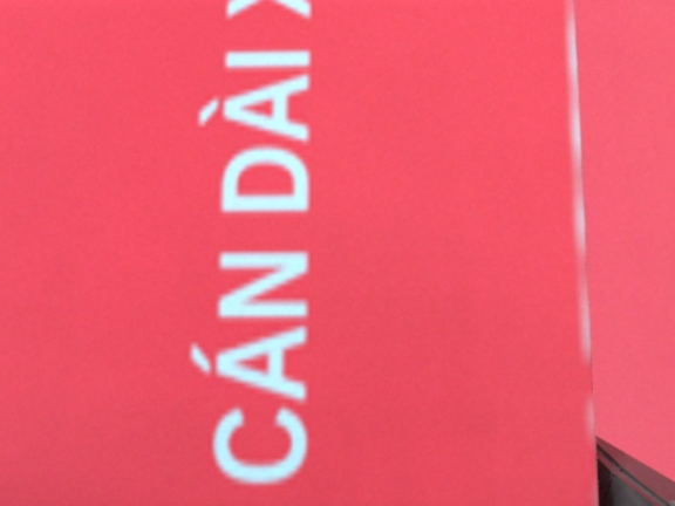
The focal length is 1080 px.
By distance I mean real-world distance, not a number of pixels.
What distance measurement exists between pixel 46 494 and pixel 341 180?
0.171ft

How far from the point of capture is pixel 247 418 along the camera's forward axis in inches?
5.11

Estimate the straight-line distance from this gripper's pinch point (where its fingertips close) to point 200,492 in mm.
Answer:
18

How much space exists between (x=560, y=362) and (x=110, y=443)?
0.055 metres

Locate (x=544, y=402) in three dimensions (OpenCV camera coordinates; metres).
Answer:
(0.025, 0.018, 0.128)

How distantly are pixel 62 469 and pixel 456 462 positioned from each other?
4.7 centimetres

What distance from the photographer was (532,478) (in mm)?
127

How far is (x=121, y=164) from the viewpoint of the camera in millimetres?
138

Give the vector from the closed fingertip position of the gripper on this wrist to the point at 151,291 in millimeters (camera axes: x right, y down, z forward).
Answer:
(-14, -18, -9)

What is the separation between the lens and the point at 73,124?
13.9 cm

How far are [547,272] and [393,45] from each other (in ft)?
0.116

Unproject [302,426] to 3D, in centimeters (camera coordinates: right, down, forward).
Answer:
(-0.4, 2.1, 12.9)

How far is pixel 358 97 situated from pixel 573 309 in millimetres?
38

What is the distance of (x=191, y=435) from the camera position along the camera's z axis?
0.425ft

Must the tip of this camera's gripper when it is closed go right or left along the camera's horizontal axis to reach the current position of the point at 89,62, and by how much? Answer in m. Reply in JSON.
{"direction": "left", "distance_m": 0.023}

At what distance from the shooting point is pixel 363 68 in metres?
0.139

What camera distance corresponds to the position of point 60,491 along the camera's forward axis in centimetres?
12.9

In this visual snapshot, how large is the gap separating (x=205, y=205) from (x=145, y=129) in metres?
0.013

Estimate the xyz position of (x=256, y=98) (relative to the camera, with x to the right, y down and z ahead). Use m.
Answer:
(-0.010, -0.020, 0.139)

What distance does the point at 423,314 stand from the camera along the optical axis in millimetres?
132

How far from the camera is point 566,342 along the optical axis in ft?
0.426
